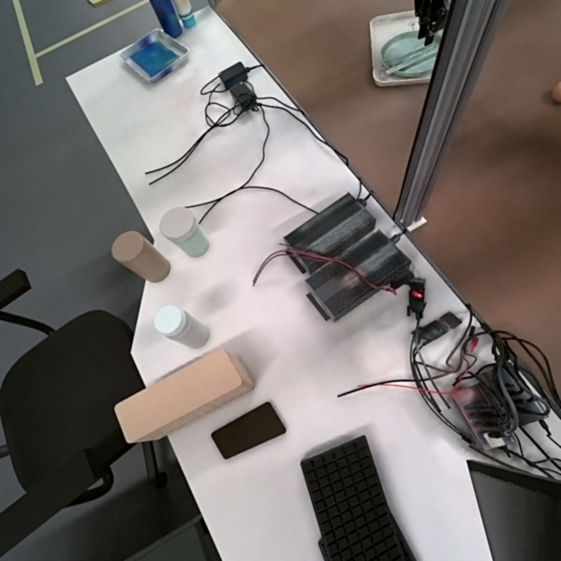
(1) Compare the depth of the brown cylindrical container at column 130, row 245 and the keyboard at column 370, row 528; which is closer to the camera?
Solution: keyboard
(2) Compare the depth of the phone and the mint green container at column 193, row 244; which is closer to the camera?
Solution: phone
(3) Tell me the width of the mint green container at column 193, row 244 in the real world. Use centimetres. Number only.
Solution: 7.5
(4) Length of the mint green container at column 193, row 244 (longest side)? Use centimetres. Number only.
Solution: 13.0
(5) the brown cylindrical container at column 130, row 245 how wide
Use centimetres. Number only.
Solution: 7.4
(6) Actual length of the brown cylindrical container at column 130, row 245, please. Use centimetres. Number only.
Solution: 14.1
